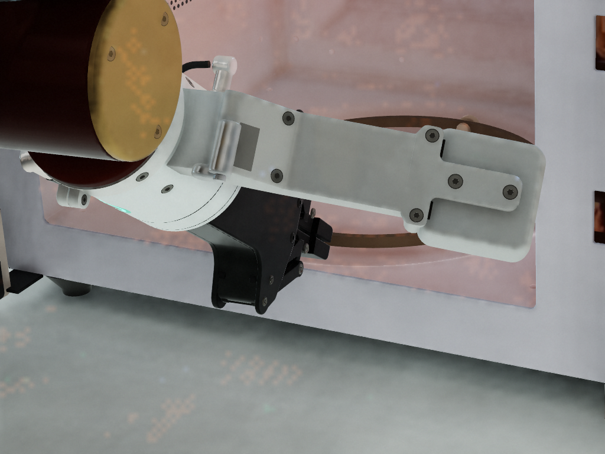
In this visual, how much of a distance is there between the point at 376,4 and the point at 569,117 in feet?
1.220

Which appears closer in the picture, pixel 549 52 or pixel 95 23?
pixel 95 23

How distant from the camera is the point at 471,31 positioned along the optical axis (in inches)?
43.92

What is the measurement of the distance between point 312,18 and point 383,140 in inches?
19.34

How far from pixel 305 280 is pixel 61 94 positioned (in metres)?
0.327

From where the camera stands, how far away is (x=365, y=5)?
115.2cm

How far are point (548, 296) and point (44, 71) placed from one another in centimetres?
32.5

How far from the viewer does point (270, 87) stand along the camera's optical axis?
1.157 metres

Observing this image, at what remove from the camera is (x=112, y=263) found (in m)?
0.958

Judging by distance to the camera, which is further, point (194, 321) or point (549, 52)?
point (194, 321)

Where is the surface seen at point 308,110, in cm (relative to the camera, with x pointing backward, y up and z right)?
(-111.4, 7.2, 0.3)

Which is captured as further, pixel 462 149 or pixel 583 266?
pixel 583 266

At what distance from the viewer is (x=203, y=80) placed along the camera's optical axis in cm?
109.9

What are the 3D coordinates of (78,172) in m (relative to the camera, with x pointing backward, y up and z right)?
(-0.659, 0.020, -0.082)

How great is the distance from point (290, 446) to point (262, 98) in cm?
35.7

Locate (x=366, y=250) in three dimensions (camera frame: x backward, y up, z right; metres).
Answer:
(-0.937, -0.012, 0.033)

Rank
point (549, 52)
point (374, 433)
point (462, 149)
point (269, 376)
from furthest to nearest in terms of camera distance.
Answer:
point (269, 376), point (374, 433), point (549, 52), point (462, 149)

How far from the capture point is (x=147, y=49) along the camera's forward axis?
61.3 centimetres

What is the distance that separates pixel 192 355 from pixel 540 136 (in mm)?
227

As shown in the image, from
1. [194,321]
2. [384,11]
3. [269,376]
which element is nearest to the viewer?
[269,376]

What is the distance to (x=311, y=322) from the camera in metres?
0.909

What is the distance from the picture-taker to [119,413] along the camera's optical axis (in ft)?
2.859

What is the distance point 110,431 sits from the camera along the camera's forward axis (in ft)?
2.809
